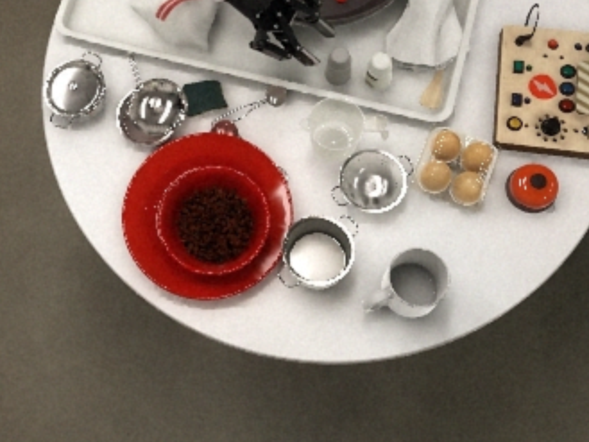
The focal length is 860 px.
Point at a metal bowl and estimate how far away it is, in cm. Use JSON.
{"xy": [373, 199], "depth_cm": 127.1}
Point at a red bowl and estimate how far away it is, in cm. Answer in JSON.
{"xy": [178, 247], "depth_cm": 125.8}
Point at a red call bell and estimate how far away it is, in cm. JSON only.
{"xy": [534, 188], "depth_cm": 121.6}
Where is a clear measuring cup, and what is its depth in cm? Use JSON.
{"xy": [330, 115], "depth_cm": 130.4}
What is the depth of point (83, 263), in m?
2.059
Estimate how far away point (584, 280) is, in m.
1.893
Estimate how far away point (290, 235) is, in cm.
121.9
